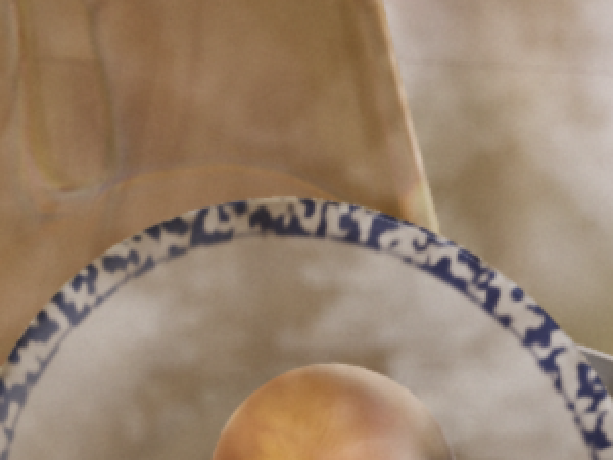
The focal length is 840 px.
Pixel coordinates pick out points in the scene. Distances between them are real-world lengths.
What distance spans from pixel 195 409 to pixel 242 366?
0.022 meters

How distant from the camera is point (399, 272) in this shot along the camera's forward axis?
0.905 ft

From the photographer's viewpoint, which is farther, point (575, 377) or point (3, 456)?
point (575, 377)

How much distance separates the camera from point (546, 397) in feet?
0.859

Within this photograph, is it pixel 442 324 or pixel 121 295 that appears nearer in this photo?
pixel 121 295

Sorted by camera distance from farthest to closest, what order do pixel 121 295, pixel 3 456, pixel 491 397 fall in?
1. pixel 491 397
2. pixel 121 295
3. pixel 3 456

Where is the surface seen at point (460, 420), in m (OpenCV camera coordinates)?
(0.051, 0.063, 0.280)

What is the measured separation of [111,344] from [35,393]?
3.2 centimetres

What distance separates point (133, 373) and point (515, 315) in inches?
4.76

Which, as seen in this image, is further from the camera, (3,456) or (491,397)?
(491,397)

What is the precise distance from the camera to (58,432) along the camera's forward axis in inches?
9.28

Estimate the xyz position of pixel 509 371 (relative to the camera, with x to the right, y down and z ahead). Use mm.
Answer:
(64, 45, 270)

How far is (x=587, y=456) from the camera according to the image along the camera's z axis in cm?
25.1

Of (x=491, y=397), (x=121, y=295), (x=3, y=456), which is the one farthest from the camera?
(x=491, y=397)

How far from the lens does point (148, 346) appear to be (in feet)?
0.863

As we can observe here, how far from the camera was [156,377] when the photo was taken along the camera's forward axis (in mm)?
267

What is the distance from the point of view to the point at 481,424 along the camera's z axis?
27.6cm

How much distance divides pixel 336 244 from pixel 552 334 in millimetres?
72

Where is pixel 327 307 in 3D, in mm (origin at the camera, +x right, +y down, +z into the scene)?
(7, 26, 284)

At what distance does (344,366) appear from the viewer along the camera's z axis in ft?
0.690

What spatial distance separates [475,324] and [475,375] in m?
0.018

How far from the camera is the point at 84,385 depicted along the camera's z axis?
0.245 m
